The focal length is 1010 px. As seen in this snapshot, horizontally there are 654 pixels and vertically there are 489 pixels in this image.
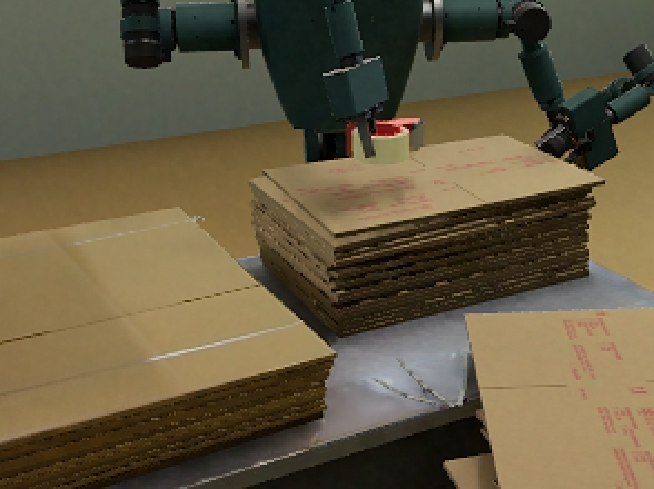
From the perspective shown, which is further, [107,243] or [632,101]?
[632,101]

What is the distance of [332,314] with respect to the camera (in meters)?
1.748

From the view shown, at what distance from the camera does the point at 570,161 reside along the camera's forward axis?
2.010 meters

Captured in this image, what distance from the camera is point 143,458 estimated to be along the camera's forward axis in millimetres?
1376

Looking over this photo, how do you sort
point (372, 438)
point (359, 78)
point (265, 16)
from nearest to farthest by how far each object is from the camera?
point (372, 438) → point (359, 78) → point (265, 16)

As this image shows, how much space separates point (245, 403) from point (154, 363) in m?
0.137

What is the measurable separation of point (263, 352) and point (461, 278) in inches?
20.58

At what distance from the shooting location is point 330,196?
5.987 ft

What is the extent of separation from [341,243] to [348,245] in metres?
0.012

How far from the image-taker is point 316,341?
1444 millimetres

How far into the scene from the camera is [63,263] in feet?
5.636

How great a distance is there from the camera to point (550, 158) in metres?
1.975

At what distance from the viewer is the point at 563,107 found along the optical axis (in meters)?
1.973

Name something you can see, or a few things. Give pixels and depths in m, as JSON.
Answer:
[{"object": "flat brown cardboard box", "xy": [357, 185], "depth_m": 1.876}, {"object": "red tape dispenser", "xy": [405, 141], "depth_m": 1.756}, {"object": "flat carton", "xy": [606, 390], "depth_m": 1.385}]

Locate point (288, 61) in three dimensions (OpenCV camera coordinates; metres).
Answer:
(-0.075, -0.360, 2.013)

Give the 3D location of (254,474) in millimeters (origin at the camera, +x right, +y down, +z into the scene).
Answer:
(-100, 320, 1398)

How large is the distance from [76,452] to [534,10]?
1254mm

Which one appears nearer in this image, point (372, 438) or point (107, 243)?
point (372, 438)
